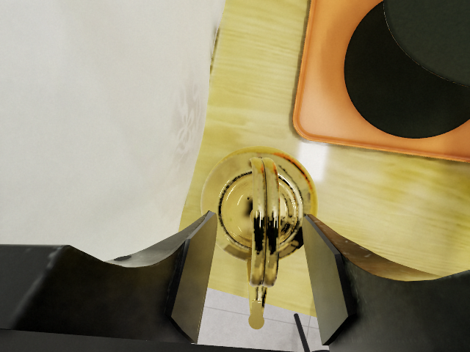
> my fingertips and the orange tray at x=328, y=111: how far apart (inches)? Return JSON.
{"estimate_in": 8.6}
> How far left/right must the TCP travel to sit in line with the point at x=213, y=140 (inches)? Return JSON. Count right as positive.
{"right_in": -2.2}
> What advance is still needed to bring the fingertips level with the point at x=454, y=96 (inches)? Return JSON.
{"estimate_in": 7.9}
